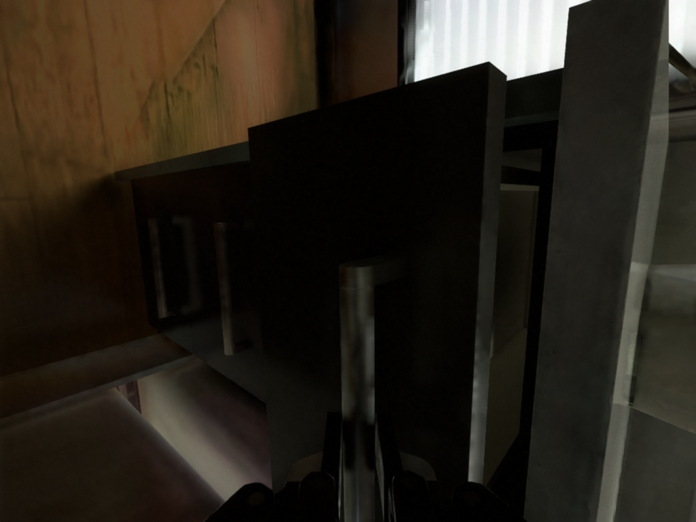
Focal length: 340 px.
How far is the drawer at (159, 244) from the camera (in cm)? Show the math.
True size ≈ 31.0 cm
Edges: (152, 176), (170, 338)
Size in pixels = sqrt((170 - 152)^2 + (338 - 176)^2) = 163 px
Distance from the camera = focal length * true size / size in pixels = 340 * 31.0 / 163 = 64.7 cm
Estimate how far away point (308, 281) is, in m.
0.200
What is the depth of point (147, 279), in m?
0.721
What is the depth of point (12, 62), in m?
0.635
